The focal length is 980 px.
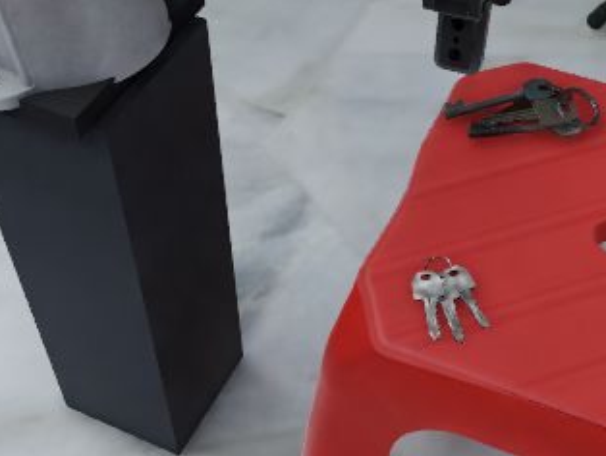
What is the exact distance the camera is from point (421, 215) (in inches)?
23.81

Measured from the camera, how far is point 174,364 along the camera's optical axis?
905mm

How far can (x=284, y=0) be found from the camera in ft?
5.039

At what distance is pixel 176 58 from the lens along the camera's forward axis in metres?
0.731

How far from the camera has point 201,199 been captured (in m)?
0.847

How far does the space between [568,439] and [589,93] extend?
26.7 centimetres

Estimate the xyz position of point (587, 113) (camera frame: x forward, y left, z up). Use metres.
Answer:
(0.666, -0.191, 0.076)

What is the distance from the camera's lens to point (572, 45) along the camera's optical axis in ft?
4.751

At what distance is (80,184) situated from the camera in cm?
72.8

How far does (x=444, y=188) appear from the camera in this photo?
2.035 ft

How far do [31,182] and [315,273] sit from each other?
1.538ft

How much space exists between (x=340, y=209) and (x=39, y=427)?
45.3 centimetres

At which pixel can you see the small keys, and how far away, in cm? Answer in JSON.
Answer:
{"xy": [437, 290], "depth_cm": 55.7}

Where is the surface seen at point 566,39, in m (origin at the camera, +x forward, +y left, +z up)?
(1.458, -0.386, 0.273)
